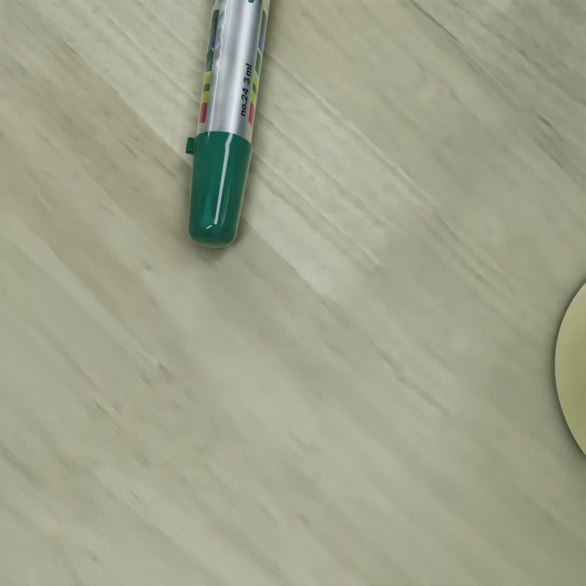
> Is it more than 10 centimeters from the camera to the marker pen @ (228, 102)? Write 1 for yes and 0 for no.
1
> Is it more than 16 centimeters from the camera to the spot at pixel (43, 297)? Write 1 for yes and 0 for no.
1
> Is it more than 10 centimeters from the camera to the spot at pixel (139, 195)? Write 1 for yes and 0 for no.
1
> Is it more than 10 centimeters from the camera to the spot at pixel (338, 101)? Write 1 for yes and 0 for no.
1
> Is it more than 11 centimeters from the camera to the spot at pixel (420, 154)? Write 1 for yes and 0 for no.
1
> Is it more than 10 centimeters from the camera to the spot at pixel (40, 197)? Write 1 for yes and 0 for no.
1
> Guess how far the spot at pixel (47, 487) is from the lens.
About 22.7 centimeters from the camera.
